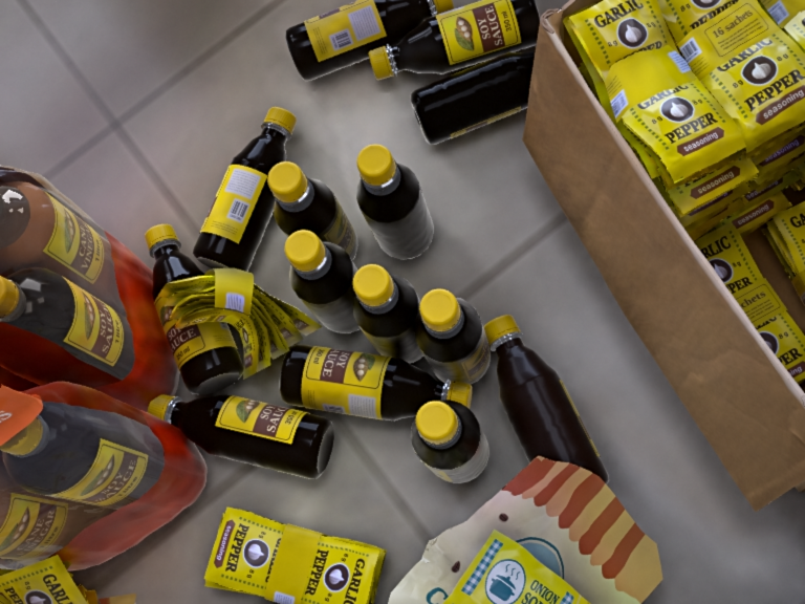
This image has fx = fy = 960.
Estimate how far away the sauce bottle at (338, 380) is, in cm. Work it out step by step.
Actual span ~ 15.5 cm
Endpoints: (279, 372), (447, 397)
Span in pixels = sqrt((447 - 279)**2 + (397 - 372)**2) = 170 px
Depth = focal length * actual span / span in pixels = 960 * 15.5 / 170 = 87.5 cm
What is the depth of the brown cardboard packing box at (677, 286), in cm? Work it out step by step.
Actual span ~ 39.4 cm
Endpoints: (538, 28), (787, 491)
Span in pixels = sqrt((787 - 538)**2 + (491 - 28)**2) = 526 px
Depth = focal length * actual span / span in pixels = 960 * 39.4 / 526 = 71.9 cm
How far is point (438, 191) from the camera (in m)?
0.974
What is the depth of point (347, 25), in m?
0.981
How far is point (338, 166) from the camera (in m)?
1.000
